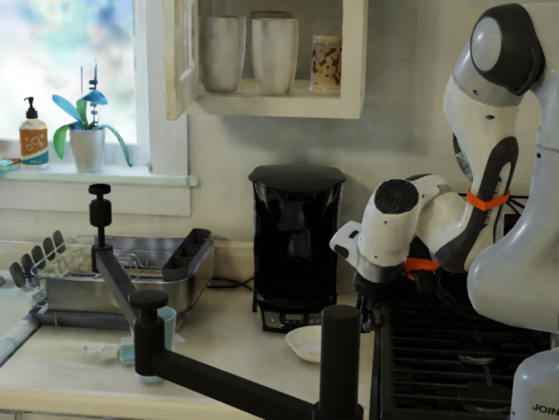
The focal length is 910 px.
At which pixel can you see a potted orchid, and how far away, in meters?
(92,149), 2.174 meters

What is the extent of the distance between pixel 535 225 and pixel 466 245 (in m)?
0.268

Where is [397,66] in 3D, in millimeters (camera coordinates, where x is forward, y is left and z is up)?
(2065, -268, 326)

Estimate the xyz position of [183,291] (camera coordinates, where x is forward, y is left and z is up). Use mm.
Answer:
(1883, 199, -169)

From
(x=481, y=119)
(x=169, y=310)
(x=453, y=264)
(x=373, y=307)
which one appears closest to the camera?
(x=481, y=119)

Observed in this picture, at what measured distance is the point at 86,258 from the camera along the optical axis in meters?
2.273

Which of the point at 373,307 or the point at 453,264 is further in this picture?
the point at 373,307

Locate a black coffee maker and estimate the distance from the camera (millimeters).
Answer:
[282,211], 1914 millimeters

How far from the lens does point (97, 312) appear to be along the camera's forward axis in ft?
6.238

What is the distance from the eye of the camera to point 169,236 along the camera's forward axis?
7.359ft

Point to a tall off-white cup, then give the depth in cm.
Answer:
[268,41], 179.0 cm

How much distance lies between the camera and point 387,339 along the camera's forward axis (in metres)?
1.830

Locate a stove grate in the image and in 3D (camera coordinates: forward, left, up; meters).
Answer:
(388, 364), at (1.713, -0.206, -0.293)

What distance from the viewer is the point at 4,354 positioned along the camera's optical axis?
1790 millimetres

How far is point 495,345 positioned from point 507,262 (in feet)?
2.749

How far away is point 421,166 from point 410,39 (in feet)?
0.964

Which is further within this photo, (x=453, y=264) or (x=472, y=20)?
(x=472, y=20)

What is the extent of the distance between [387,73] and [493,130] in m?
0.778

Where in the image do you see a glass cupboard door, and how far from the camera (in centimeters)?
(185, 92), 161.8 centimeters

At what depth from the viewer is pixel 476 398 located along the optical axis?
1.661m

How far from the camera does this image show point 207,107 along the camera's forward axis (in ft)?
5.953

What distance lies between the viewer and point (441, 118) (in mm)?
2082
